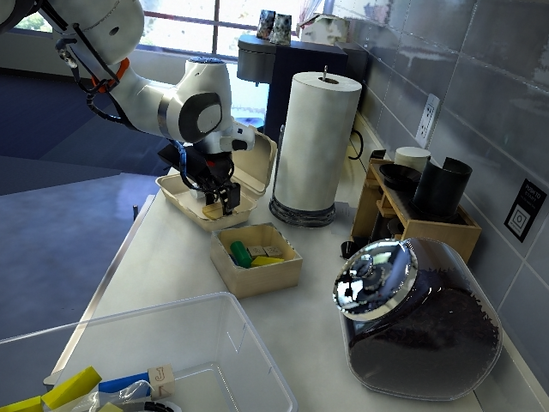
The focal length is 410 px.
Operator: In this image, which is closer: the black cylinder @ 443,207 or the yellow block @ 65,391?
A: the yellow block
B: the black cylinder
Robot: A: the yellow block
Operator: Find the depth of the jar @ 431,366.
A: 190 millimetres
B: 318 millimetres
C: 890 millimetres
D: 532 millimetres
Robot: D: 532 millimetres
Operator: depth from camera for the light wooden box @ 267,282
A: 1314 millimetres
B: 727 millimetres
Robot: B: 727 millimetres
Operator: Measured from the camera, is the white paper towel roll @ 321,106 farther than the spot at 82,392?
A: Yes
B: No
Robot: A: Yes
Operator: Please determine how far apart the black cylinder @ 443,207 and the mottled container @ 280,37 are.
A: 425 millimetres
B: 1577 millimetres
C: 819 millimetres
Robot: C: 819 millimetres
